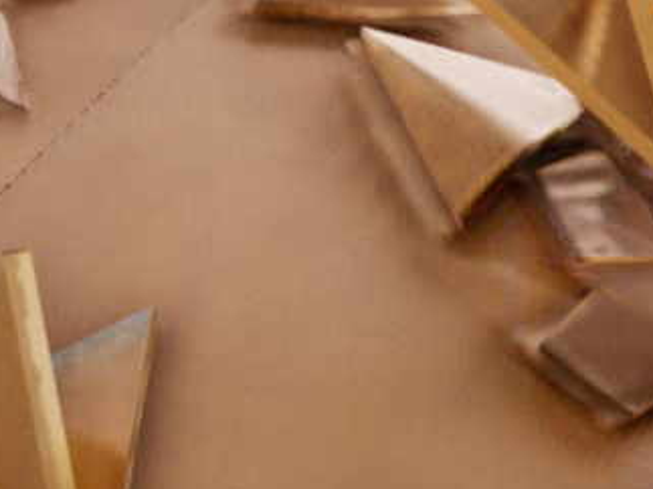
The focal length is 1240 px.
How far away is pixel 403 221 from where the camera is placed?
27.1cm

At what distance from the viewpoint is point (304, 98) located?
0.290m

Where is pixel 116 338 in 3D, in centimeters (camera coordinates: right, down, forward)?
(-4.0, 1.8, 24.4)

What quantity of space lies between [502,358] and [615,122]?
0.213ft

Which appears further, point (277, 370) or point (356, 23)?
point (356, 23)

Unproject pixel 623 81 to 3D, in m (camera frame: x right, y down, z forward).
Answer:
(0.050, -0.028, 0.206)

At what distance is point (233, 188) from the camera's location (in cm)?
27.4

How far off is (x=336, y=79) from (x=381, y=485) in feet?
0.341

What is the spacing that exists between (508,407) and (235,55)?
108 millimetres

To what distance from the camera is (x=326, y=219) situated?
0.270 metres

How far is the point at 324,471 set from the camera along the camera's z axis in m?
0.235

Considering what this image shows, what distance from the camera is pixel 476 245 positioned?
26.8cm

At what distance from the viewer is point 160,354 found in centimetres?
24.9

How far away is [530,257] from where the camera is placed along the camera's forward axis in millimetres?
267

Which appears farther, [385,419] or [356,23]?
[356,23]

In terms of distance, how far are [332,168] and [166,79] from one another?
44 millimetres

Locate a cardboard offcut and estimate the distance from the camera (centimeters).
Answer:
[597, 235], 26.6 centimeters
